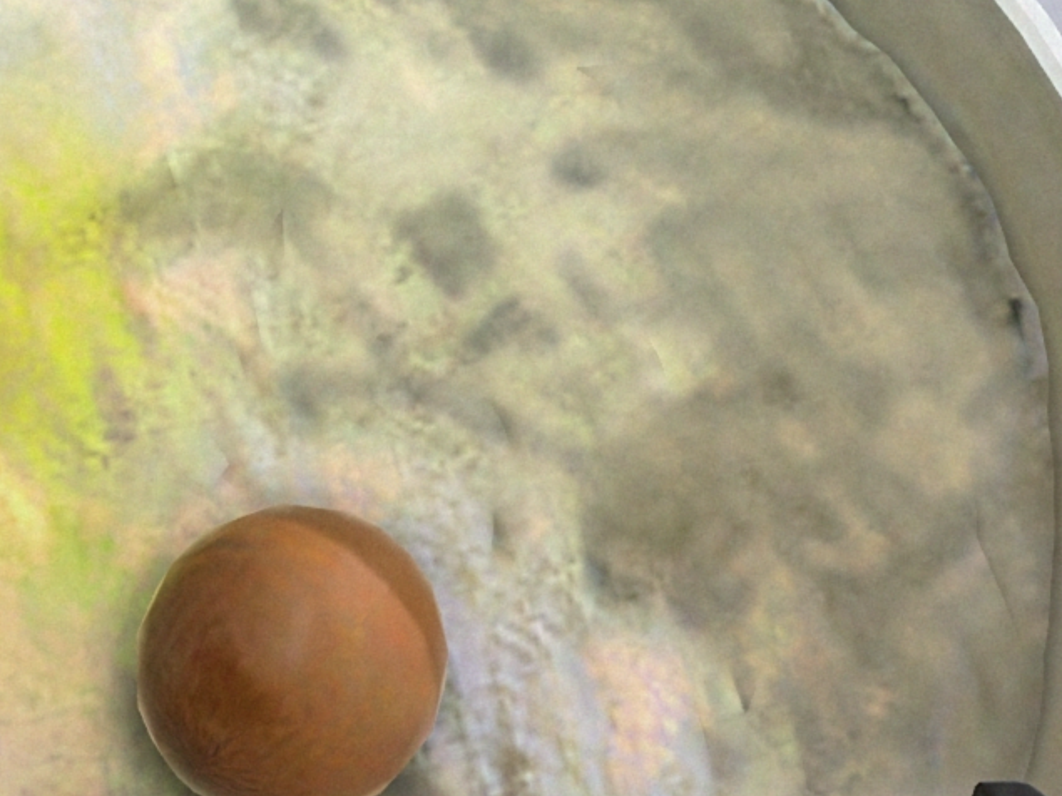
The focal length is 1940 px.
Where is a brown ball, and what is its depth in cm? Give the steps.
Location: (236, 668)
Endpoints: (137, 663), (448, 663)
Apparent size = 448 - 137 = 311 px
True size: about 2.6 cm
Distance from the camera = focal length * true size / apparent size = 1940 * 2.6 / 311 = 16.2 cm
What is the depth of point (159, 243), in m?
0.189
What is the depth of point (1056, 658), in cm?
18.6
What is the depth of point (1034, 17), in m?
0.173
